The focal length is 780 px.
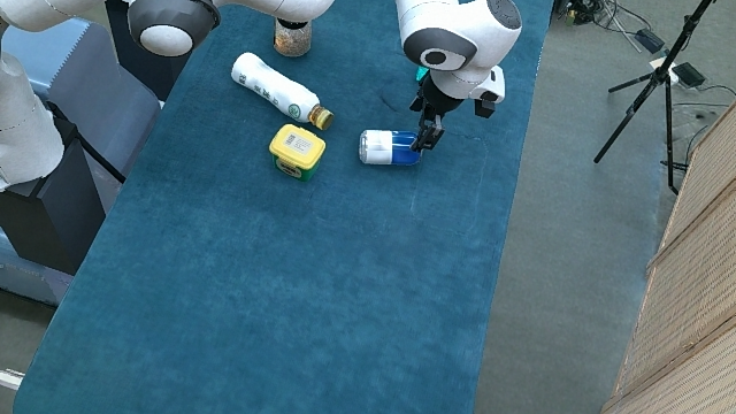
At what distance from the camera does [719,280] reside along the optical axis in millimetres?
1700

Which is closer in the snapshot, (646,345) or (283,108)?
(283,108)

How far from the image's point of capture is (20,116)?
127.1 cm

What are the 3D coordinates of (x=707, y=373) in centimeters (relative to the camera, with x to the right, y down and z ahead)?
(63.6, 31.1, 145.8)

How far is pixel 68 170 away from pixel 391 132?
613 millimetres

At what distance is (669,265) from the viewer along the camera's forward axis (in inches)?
83.95

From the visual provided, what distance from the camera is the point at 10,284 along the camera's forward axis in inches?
72.10

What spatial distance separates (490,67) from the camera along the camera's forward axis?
4.026 ft

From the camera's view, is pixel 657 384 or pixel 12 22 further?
pixel 657 384

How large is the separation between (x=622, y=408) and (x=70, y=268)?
1.33 m

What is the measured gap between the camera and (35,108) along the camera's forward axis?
1305mm

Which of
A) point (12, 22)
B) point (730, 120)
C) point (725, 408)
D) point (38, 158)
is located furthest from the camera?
point (730, 120)

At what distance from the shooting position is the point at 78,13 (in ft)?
3.46

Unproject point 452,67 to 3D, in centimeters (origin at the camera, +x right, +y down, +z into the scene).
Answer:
(13.0, -21.5, 119.7)

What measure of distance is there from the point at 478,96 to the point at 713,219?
3.178 feet

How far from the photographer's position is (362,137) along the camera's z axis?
1472 mm

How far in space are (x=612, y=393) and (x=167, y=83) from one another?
1.39 metres
